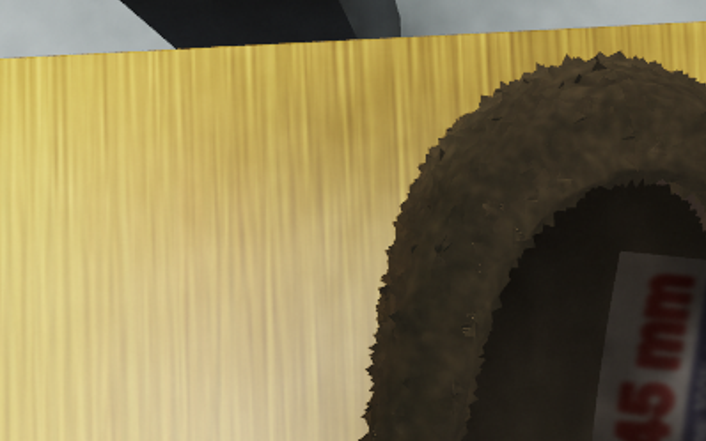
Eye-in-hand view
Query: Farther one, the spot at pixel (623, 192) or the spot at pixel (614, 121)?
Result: The spot at pixel (623, 192) is further.
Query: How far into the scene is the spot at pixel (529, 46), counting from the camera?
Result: Looks like 0.290 m.
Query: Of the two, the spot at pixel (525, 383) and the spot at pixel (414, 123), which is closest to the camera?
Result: It looks like the spot at pixel (525, 383) is nearer.
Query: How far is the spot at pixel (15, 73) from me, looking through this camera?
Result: The camera is 0.312 m from the spot at pixel (15, 73).
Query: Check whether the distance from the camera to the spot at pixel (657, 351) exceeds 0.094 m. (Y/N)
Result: Y
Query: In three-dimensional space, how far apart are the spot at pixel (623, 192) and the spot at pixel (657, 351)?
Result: About 0.027 m apart.
